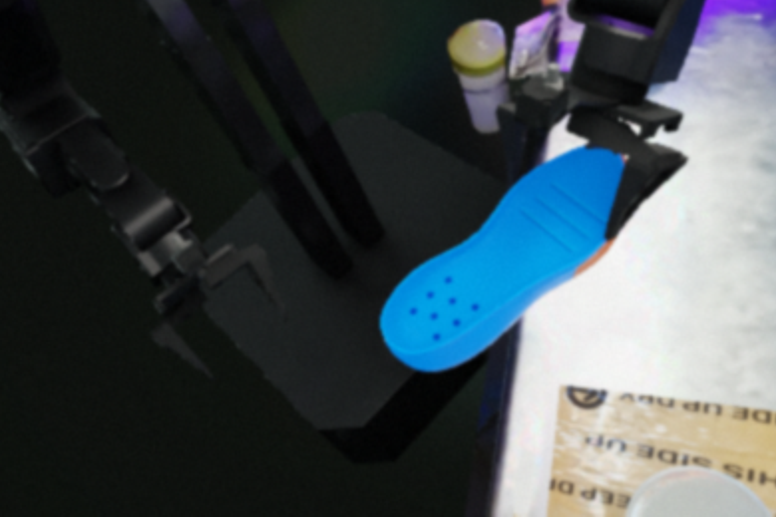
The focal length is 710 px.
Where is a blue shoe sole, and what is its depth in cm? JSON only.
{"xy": [544, 207], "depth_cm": 57.2}
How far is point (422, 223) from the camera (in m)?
1.453
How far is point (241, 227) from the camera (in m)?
1.612
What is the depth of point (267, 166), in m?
1.164
